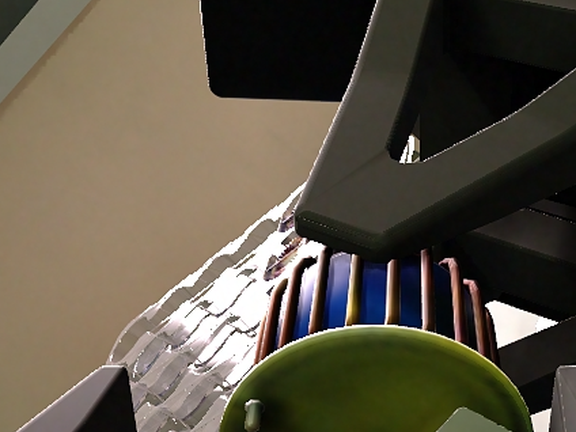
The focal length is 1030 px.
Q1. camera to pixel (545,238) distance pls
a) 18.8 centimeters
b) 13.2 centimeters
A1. a

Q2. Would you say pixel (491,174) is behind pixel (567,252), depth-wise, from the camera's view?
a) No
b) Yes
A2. a

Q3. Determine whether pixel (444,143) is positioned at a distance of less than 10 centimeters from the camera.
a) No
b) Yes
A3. a

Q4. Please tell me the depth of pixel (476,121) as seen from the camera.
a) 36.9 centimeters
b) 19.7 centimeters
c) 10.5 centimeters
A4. b

